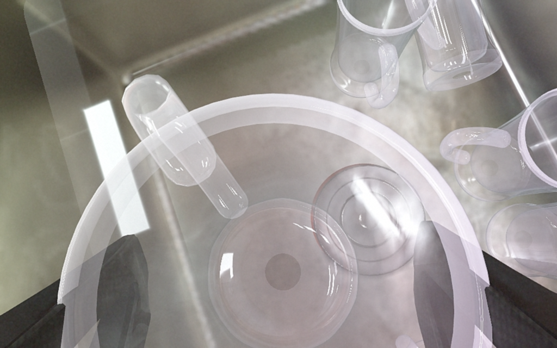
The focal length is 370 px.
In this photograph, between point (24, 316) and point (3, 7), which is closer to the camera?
point (24, 316)

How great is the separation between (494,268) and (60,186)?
0.26 m

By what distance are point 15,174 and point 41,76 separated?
0.10 meters

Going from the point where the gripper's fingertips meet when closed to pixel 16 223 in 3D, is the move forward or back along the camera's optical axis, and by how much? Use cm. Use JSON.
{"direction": "forward", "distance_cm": 10.6}

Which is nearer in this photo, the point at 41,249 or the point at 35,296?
the point at 35,296

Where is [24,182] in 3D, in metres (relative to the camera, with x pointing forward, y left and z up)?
(0.220, 0.149, -0.005)

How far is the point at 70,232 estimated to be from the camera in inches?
9.62

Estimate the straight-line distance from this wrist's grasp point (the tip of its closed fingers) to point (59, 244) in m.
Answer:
0.19

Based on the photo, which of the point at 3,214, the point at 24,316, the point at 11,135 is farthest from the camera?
the point at 11,135

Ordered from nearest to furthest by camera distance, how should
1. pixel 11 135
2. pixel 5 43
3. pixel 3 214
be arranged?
pixel 3 214 → pixel 11 135 → pixel 5 43

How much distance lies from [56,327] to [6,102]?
0.23m

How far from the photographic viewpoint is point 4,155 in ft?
0.70

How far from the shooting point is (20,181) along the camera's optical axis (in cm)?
21.8

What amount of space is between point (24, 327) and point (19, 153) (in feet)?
0.68

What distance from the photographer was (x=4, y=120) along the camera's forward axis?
22.3cm

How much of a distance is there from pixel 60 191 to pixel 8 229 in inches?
2.26

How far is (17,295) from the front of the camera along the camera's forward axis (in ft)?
0.61

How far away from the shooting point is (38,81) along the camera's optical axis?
0.898 feet

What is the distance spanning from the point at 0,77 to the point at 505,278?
284 mm

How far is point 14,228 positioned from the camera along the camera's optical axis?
200mm

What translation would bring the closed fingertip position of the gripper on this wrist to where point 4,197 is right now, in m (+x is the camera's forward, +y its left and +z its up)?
(0.105, 0.147, 0.007)

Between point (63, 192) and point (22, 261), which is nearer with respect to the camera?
point (22, 261)

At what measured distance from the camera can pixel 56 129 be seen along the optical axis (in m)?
0.27

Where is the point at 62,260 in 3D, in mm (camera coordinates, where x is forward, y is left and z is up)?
(227, 131, -52)

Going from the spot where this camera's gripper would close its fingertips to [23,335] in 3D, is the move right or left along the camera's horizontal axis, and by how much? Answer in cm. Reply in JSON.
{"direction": "left", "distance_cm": 3.7}

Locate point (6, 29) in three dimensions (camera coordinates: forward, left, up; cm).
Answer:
(26.0, 18.9, 10.0)

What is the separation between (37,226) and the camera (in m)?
0.22
